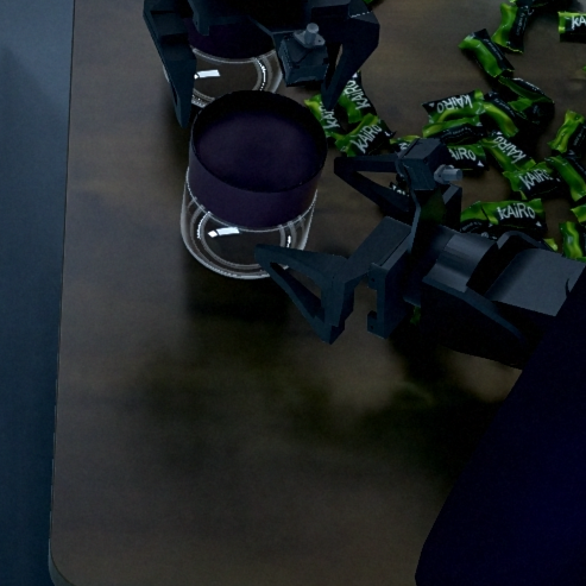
camera to the purple lid @ (258, 167) distance pls
A) 0.87 metres B) 3.43 metres C) 1.73 metres
Answer: C
how far is it the purple lid @ (258, 167) to the green candy @ (370, 138)
A) 1.52 metres B) 0.72 metres C) 0.16 metres D) 0.34 metres
Answer: C
Guess how far the green candy @ (370, 138) is from the lens.
A) 5.98 metres B) 2.75 metres C) 1.86 metres D) 4.05 metres
Answer: C
